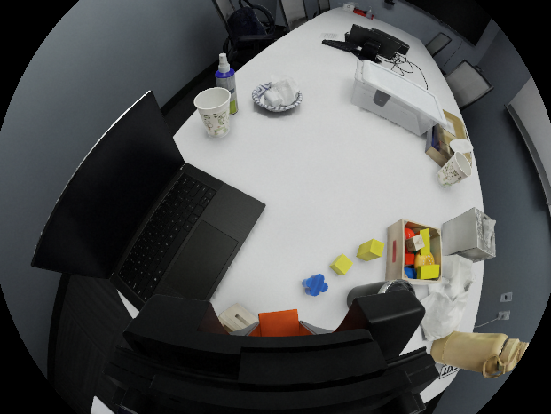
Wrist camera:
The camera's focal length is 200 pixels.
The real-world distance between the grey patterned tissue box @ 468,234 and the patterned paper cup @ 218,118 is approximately 67 centimetres.
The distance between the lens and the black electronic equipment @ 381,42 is 64 centimetres.
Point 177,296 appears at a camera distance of 33 centimetres.
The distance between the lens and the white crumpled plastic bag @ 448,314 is 28 centimetres.
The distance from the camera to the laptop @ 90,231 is 24 centimetres.
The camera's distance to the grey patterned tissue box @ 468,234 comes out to 31 centimetres.
